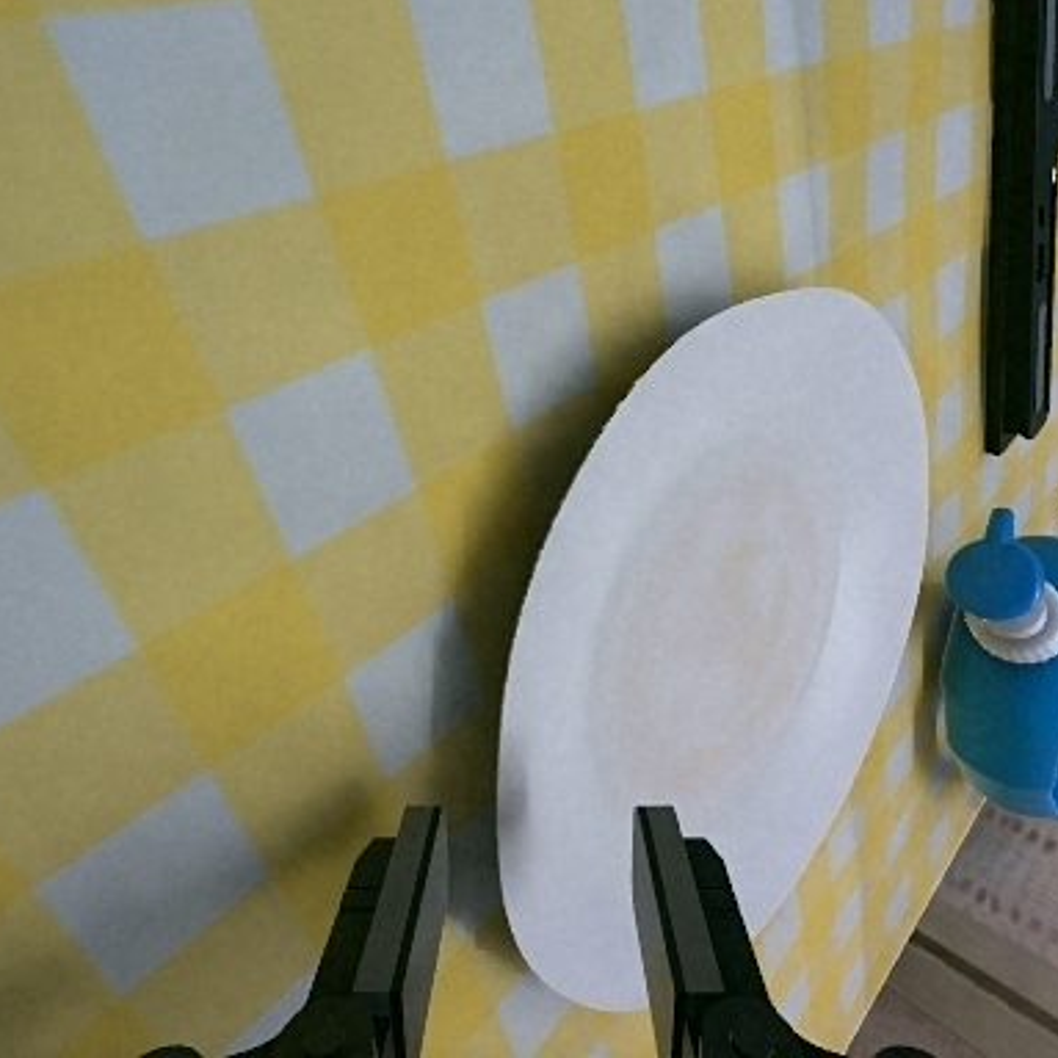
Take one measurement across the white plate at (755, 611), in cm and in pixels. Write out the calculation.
True size ≈ 19.2 cm
Opposite edges: (586, 1005), (825, 287)
Apparent size = √((825 - 586)² + (1005 - 287)²) = 757 px
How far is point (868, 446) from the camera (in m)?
0.242
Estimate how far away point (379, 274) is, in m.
0.125
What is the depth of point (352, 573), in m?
0.131
